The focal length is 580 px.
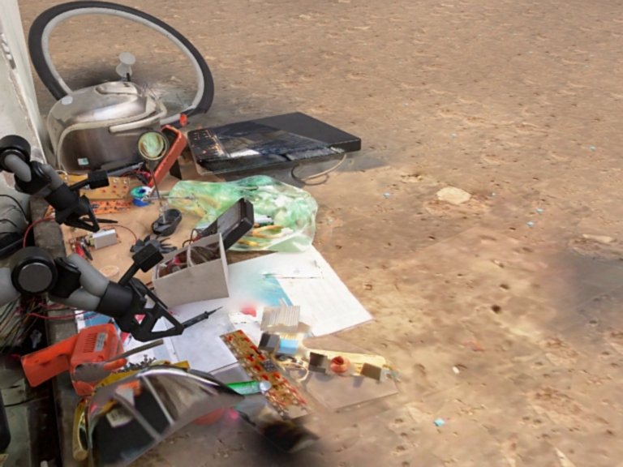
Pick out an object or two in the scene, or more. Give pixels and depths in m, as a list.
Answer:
- black flat rectangular slab (286, 132): 1.805 m
- white cardboard parts box (180, 268): 1.180 m
- circuit board (252, 360): 1.097 m

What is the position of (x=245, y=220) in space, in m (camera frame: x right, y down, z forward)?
(-0.144, -0.027, 1.254)

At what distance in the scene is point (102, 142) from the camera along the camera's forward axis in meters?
1.635

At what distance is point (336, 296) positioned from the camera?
1245 millimetres

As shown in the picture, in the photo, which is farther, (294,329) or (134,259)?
(294,329)

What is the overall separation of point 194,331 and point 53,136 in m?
0.845

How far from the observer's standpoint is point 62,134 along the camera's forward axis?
5.286 ft

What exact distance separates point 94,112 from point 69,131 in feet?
0.288

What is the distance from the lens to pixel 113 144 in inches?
65.09

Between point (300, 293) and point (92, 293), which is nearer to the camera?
point (92, 293)

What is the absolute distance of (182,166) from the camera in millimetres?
1738

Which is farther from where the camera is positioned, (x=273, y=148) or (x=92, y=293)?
(x=273, y=148)

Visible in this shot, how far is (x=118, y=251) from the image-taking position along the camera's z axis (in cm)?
138.7

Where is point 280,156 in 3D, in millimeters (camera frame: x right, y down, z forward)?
(-91, -226, 1683)

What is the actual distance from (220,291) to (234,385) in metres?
0.245

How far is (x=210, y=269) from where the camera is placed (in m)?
1.178

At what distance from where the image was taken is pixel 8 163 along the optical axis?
1.146 meters

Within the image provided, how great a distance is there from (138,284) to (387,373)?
0.477 m
